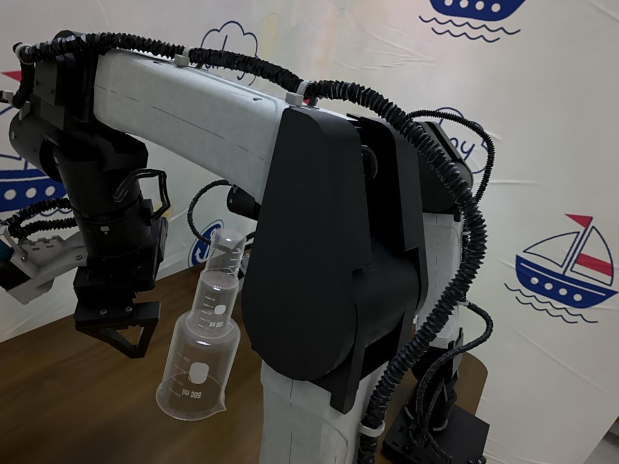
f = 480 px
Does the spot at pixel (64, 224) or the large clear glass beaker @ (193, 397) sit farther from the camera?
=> the large clear glass beaker @ (193, 397)
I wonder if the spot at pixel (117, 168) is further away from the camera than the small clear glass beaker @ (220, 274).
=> no
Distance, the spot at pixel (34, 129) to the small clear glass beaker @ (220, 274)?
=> about 0.262 metres
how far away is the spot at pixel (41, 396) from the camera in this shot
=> about 0.608 metres
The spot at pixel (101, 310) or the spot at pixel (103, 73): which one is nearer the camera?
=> the spot at pixel (103, 73)
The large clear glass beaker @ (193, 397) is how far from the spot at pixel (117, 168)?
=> about 0.381 metres
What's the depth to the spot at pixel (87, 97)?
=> about 0.329 metres
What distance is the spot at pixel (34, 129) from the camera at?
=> about 0.398 metres
